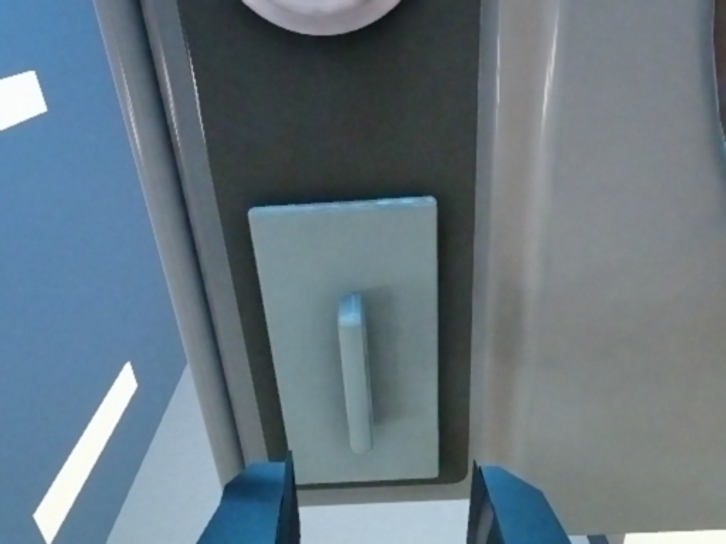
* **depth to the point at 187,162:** 14.8 cm
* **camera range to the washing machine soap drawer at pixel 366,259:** 15.3 cm
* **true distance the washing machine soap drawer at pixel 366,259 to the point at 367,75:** 4.8 cm
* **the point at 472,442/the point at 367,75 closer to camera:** the point at 367,75
